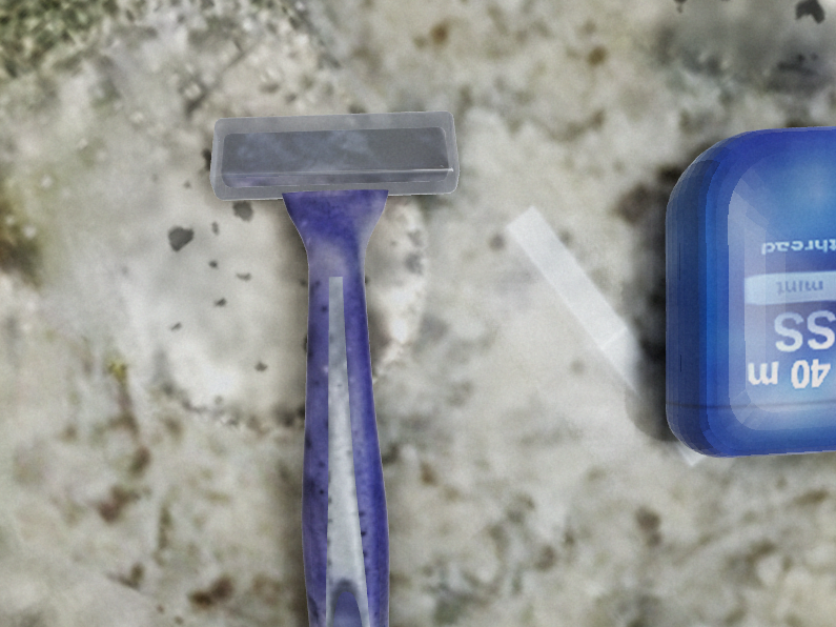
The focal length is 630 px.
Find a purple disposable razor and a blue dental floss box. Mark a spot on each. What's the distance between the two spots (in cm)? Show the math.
Purple disposable razor: at (340, 452), depth ≈ 9.3 cm
Blue dental floss box: at (828, 245), depth ≈ 9.6 cm
Gap across the image ≈ 8.2 cm
Depth gap = 9.6 − 9.3 = 0.3 cm
Distance = √(gap across the image² + depth gap²) = √(8.2² + 0.3²) = 8.2 cm
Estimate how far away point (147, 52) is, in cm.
11.2
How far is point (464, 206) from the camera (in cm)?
11.4
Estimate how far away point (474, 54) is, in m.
0.112
